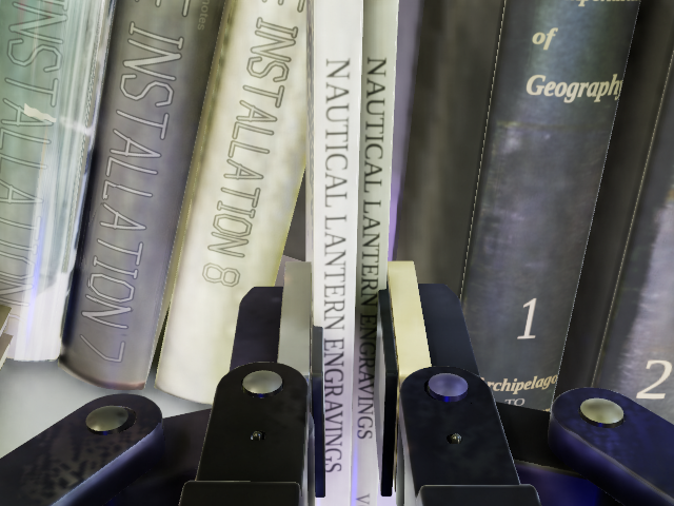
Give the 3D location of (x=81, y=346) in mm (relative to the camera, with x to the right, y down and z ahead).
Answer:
(-109, 40, 371)

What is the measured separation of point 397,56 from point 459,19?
16.4 cm

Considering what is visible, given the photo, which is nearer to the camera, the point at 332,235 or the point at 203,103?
the point at 332,235

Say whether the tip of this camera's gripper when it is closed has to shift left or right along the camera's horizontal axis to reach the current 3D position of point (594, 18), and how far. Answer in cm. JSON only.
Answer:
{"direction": "right", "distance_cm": 7.3}

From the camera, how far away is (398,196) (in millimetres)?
533

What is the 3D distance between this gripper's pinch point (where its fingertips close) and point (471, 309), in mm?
149

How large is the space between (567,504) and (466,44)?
235 mm

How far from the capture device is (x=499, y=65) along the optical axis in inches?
10.27

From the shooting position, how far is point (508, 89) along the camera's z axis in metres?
0.263

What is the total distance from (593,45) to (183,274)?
19.1 centimetres

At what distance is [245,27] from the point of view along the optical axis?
1.047 ft

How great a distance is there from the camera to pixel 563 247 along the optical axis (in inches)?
11.35

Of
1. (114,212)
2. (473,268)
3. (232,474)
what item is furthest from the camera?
(114,212)

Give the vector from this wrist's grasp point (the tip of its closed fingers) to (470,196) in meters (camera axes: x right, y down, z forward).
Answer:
(0.043, -0.028, 0.136)

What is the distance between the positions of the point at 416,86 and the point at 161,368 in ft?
0.634

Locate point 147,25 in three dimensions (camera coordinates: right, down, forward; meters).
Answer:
(-0.068, -0.081, 0.311)

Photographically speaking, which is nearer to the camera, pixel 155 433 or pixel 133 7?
pixel 155 433

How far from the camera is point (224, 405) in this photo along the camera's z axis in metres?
0.107

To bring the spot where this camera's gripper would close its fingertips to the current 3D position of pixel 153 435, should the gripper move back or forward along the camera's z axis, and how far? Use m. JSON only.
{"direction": "back", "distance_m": 0.052}

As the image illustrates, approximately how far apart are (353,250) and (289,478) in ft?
0.127

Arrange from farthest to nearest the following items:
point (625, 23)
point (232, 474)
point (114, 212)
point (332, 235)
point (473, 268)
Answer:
1. point (114, 212)
2. point (473, 268)
3. point (625, 23)
4. point (332, 235)
5. point (232, 474)

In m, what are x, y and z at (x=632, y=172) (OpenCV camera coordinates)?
(0.093, -0.025, 0.274)

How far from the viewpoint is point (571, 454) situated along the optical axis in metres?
0.104

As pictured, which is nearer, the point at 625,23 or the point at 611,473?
the point at 611,473

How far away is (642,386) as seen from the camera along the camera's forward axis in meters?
0.293

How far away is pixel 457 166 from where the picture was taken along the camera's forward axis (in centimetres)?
31.9

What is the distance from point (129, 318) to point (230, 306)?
0.139ft
